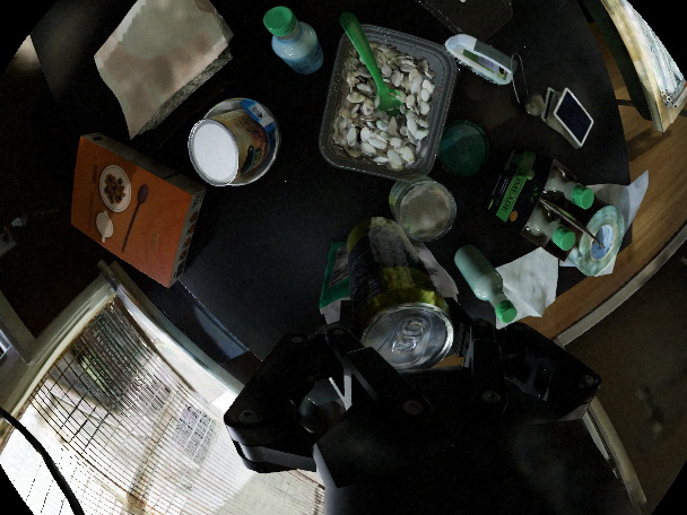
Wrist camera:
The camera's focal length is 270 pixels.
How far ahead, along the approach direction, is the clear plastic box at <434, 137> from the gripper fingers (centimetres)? About 16.9 centimetres.
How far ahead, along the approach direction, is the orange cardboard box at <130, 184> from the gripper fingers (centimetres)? About 19.5 centimetres.
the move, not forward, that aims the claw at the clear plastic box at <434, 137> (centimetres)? 7.5 centimetres right, 14.4 centimetres up.
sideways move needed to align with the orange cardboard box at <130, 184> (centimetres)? 37.9 centimetres left.
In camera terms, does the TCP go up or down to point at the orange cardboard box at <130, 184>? Up.
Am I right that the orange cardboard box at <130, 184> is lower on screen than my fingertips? No.
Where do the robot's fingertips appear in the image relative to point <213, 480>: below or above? Above.
